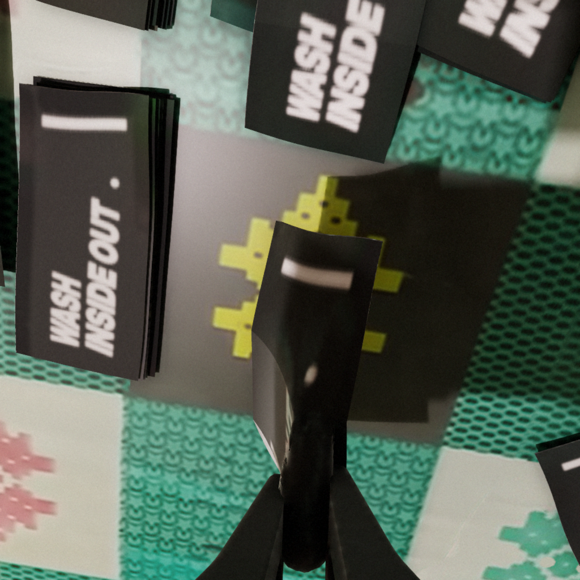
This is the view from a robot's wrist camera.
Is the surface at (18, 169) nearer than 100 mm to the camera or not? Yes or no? No
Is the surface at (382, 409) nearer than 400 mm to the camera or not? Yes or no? Yes
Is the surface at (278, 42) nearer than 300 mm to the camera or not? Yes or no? Yes
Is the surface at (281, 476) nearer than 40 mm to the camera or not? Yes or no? No
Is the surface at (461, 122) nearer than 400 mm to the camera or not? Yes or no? Yes
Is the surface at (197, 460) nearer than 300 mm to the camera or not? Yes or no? Yes
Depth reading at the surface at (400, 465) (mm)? About 198 mm
